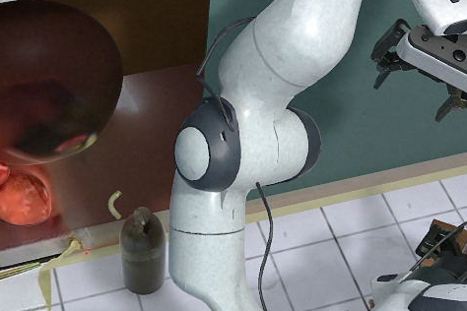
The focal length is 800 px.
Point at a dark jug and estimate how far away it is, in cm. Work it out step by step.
Pixel: (145, 250)
Opposite edges: (120, 250), (166, 250)
Size in the image = 166 - 120 = 46 px
Actual size ≈ 8.8 cm
Depth = focal length × actual size / size in the image = 800 × 8.8 / 46 = 153.0 cm
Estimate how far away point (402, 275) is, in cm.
108.4
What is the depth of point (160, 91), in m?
1.87
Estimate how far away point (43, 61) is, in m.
1.45
